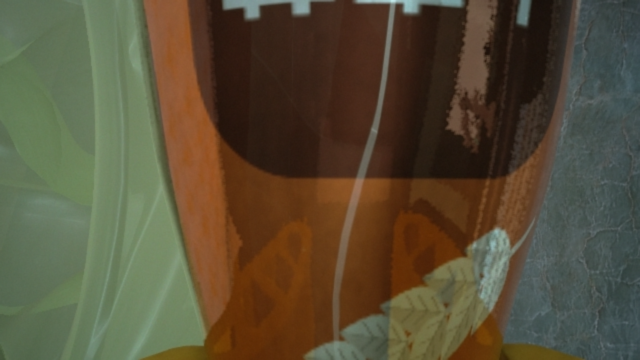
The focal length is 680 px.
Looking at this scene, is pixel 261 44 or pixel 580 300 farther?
pixel 580 300

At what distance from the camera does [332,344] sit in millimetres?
71

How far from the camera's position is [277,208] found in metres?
0.07

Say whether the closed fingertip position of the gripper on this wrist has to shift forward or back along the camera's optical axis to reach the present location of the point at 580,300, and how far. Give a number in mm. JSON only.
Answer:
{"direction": "forward", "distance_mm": 254}

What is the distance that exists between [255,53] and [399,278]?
2.7 centimetres

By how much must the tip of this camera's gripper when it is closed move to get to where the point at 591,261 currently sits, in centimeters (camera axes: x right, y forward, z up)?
(13.6, 25.3, -1.8)

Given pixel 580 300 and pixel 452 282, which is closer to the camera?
pixel 452 282

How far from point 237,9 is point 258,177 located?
0.054ft

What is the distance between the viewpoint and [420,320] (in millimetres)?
71

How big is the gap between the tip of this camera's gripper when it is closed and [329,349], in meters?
0.03

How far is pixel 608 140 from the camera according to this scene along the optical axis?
355 millimetres

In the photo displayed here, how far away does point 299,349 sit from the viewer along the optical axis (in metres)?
0.07

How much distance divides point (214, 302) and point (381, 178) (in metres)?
0.03

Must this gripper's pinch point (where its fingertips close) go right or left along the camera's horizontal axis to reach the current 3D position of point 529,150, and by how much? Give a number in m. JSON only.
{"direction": "right", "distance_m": 0.018}

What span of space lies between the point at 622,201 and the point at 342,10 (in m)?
0.33

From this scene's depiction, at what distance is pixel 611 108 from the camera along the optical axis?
35.5 centimetres

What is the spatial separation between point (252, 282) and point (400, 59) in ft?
0.09

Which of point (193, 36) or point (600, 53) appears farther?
point (600, 53)

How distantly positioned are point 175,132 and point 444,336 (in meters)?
0.04

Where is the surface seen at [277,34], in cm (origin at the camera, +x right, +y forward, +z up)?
(-0.4, 6.5, 1.4)

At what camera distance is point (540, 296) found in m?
0.37

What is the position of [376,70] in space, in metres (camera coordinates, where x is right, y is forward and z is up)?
(0.005, 0.064, 0.010)

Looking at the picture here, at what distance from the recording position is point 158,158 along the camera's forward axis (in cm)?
8.2

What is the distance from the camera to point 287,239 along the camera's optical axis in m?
0.07

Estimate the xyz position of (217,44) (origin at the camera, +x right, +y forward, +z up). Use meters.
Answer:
(-0.010, 0.068, 0.014)
